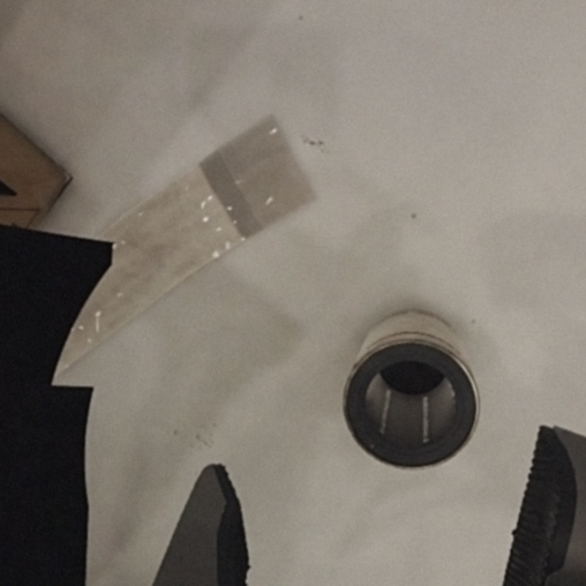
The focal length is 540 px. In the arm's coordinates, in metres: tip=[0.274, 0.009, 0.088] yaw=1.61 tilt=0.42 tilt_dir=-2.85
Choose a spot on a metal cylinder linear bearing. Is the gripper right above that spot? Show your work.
Metal cylinder linear bearing: at (412, 333)
Going straight down, the gripper lands at: (396, 339)
Offset right in the image ≈ 0.008 m
Offset up in the image ≈ 0.016 m
Image right, in the arm's axes = (cos(yaw), sin(yaw)) = (cos(1.61), sin(1.61)) = (-0.039, 0.999)
Image up, in the arm's axes = (-sin(yaw), cos(yaw)) = (-0.999, -0.039)
Move = offset right × image right + offset up × image up = 0.008 × (-0.039, 0.999) + 0.016 × (-0.999, -0.039) = (-0.016, 0.007) m
Target = tip + move = (0.274, 0.009) + (-0.016, 0.007) = (0.258, 0.016) m
Distance to move = √((-0.016)² + 0.007²) = 0.017 m
Lined up (within 0.02 m)? 0.017 < 0.02, so yes
